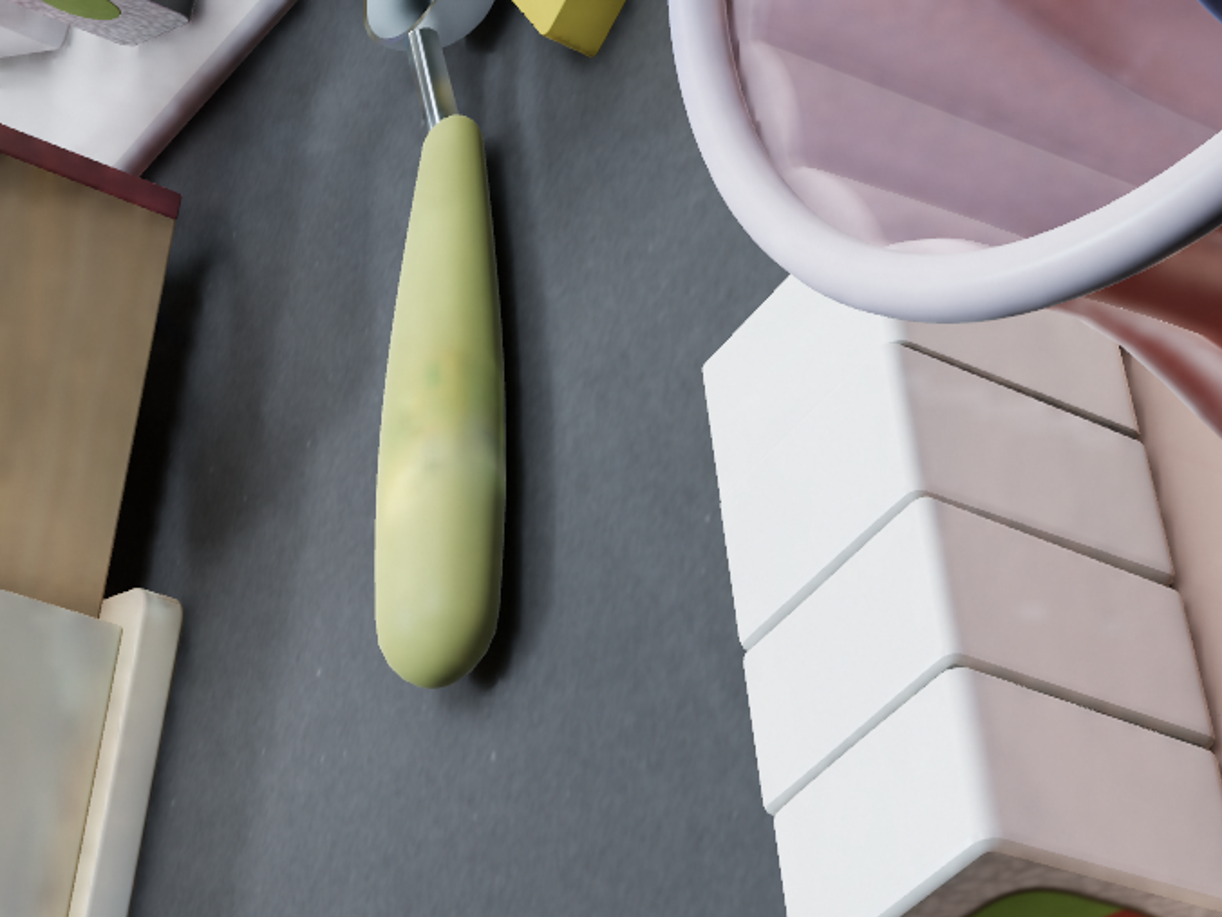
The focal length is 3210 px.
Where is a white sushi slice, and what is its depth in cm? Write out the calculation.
Location: (883, 633)
Opposite edges: (744, 671), (1183, 605)
Size in the image = sqrt((1183 - 744)**2 + (671 - 605)**2) = 444 px
Physical size ~ 5.0 cm
Depth = focal length * physical size / size in the image = 3210 * 5.0 / 444 = 36.1 cm
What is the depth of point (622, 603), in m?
0.47
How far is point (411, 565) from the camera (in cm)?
49.2
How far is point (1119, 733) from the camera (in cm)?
34.2
